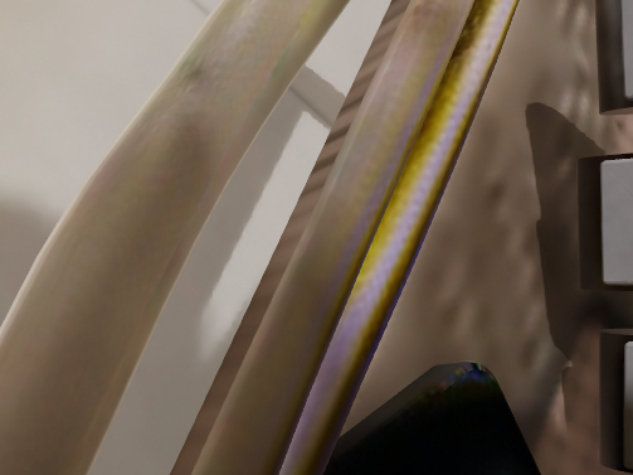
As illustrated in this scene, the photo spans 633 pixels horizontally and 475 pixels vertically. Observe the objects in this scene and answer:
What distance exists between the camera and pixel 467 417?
16.6 centimetres

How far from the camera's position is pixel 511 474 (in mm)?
170

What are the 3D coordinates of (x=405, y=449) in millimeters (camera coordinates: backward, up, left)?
(-155, -39, -17)

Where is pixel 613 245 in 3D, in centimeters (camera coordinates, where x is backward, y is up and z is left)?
(-17.9, -0.2, -6.1)

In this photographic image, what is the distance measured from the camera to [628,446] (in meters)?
0.17

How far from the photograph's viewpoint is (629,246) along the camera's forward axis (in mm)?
177

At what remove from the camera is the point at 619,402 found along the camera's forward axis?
17.9 cm

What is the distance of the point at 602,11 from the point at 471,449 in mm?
94

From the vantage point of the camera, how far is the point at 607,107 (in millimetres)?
181

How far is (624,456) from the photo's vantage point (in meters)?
0.18

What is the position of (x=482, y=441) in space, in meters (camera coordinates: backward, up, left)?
(-0.167, -0.041, -0.033)

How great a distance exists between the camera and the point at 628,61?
0.570ft

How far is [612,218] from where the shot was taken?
179 millimetres
